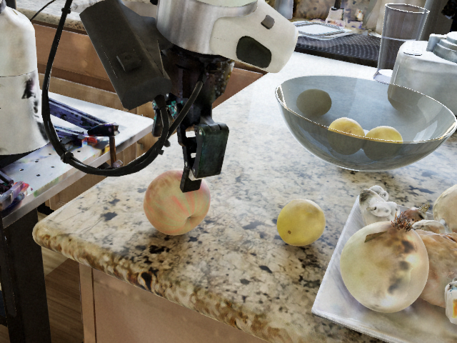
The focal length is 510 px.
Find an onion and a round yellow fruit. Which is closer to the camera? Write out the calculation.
Onion: at (388, 273), depth ≈ 49.5 cm
Round yellow fruit: at (292, 229), depth ≈ 61.8 cm
Comparison: 49.5 < 61.8
Closer to the camera: onion
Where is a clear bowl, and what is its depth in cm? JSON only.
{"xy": [300, 106], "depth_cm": 93.1}
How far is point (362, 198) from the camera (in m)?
0.68
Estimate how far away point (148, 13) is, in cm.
208.4
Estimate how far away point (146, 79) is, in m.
0.40
